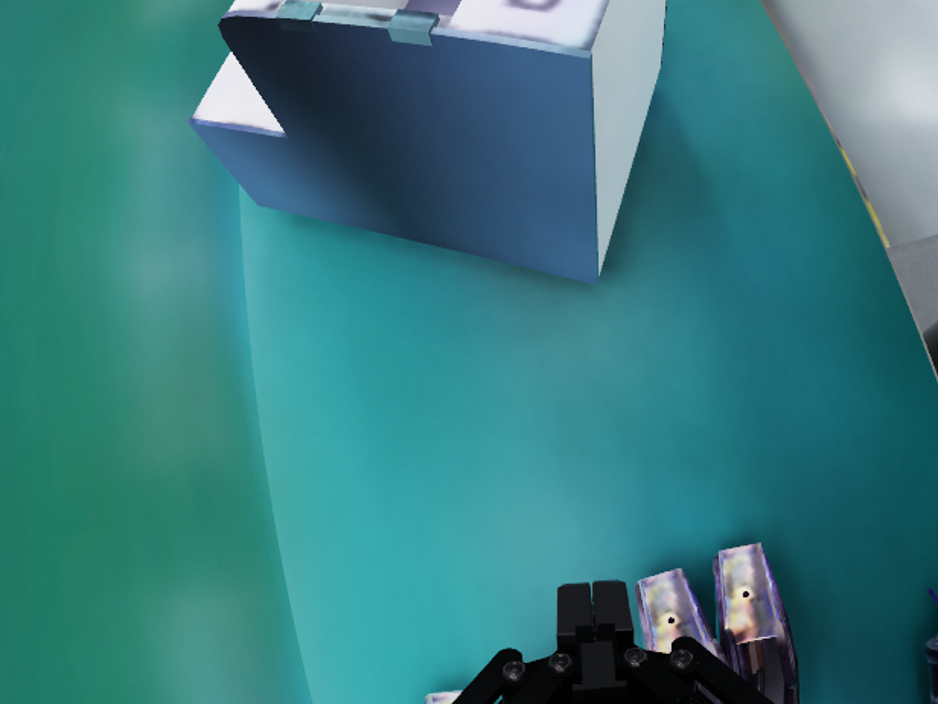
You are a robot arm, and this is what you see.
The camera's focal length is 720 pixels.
Centering the tool tip on the screw feeder box seen at (548, 37) calls for a sideways translation of 10 millimeters to the left.
Measured along the approach axis, the fingertips are short of the screw feeder box seen at (548, 37) by 44 millimeters.
Along the gripper's pointing direction, the spot at (509, 151) lies ahead of the fingertips by 83 millimeters.
Counting only the direction the gripper points, the spot at (51, 611) is ahead of the jaw tips by 74 millimeters.
The left/right gap between the gripper fingers and the spot at (51, 611) measures 264 millimeters to the left.
In this camera frame, the fingers aim at the screw feeder box seen at (548, 37) once they move up.
